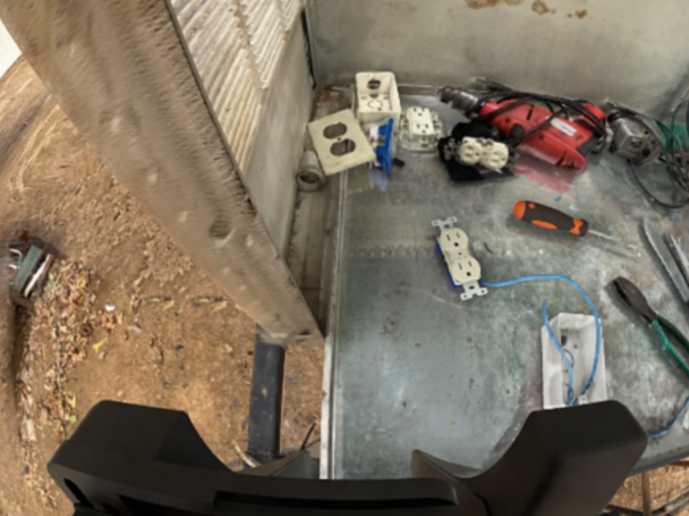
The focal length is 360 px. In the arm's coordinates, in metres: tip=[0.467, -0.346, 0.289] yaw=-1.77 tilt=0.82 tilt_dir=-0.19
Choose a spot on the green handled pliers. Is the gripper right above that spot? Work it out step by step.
Green handled pliers: at (632, 294)
Spot straight below the gripper: (363, 442)
Gap right in the image ≈ 0.363 m
Gap up in the image ≈ 0.157 m
Image right, in the arm's axes = (cos(yaw), sin(yaw)) = (cos(-1.77), sin(-1.77)) = (-0.198, -0.980)
Image up, in the arm's axes = (-sin(yaw), cos(yaw)) = (0.980, -0.198)
Move = gap right × image right + gap up × image up = 0.363 × (-0.198, -0.980) + 0.157 × (0.980, -0.198) = (0.082, -0.387) m
New position = tip + move = (0.467, -0.346) + (0.082, -0.387) = (0.549, -0.733) m
Distance to move = √(0.082² + (-0.387)²) = 0.396 m
Lined up (within 0.02 m)? 0.396 ≥ 0.02, so no
